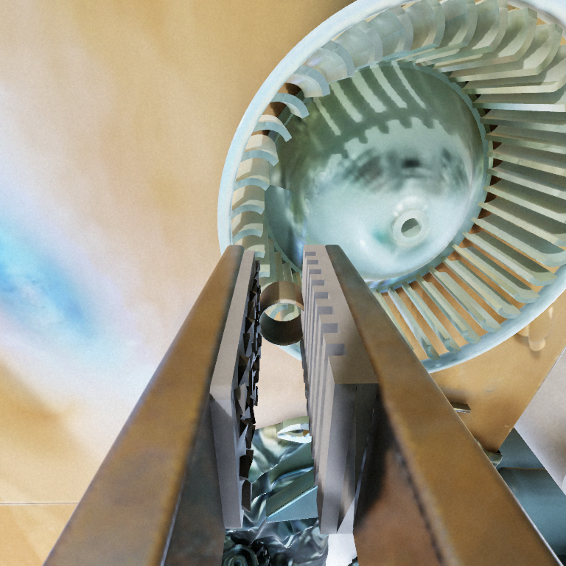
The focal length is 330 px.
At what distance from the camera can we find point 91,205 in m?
0.18

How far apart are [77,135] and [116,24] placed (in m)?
0.05

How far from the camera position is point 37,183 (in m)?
0.17

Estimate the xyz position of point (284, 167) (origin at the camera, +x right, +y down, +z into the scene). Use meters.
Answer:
(0.001, -0.057, 0.164)

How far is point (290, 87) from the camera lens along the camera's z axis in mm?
155

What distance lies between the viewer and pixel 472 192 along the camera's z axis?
6.86 inches

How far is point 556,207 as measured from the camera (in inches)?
5.57

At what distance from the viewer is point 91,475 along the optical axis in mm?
294

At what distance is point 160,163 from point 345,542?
436 millimetres

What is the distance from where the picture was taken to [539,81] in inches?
4.47

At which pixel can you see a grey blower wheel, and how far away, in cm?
(360, 122), 14.1 cm

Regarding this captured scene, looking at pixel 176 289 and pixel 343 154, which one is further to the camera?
pixel 176 289

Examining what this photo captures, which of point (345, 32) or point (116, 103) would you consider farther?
point (116, 103)

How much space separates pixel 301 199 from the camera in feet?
0.52

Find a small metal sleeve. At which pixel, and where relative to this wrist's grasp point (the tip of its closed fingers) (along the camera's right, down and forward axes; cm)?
(273,333), offset (-0.2, 0.7, -0.1)

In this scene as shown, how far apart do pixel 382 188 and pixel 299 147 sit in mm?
49

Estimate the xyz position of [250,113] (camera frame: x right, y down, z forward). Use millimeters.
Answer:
(-10, -53, 103)

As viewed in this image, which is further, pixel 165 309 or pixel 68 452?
pixel 68 452

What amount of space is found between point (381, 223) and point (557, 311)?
0.18 metres
